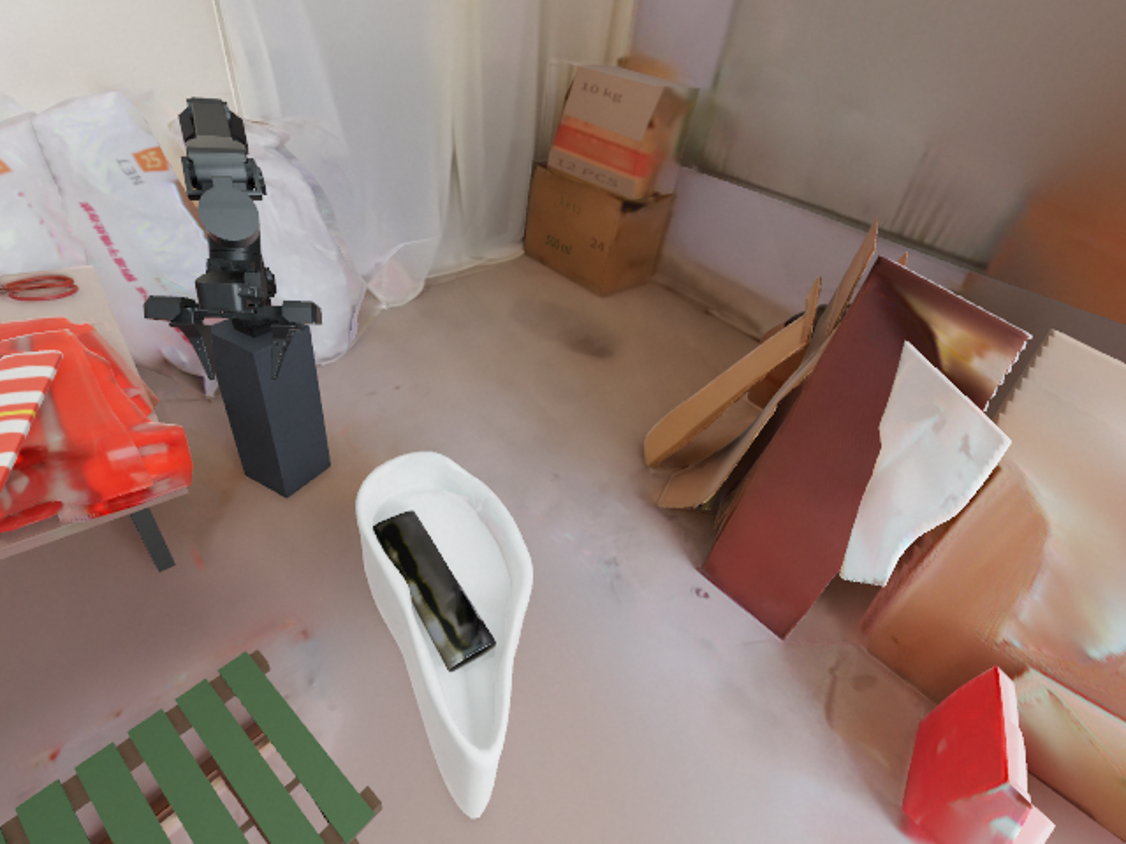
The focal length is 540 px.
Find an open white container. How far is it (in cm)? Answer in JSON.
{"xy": [502, 556], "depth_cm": 104.9}
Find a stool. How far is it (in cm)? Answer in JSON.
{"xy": [273, 804], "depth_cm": 59.4}
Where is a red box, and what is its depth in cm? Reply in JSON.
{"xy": [975, 786], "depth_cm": 83.3}
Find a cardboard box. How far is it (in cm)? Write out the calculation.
Position in the image: (628, 146)
Edges: (554, 115), (683, 149)
Size in the image = √((683 − 554)² + (149 − 115)²) = 133 px
Real size ≈ 55.6 cm
Depth = focal length × real size / size in the image = 540 × 55.6 / 133 = 225.7 cm
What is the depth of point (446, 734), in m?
0.735
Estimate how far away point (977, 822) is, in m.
0.794
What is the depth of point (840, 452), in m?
0.971
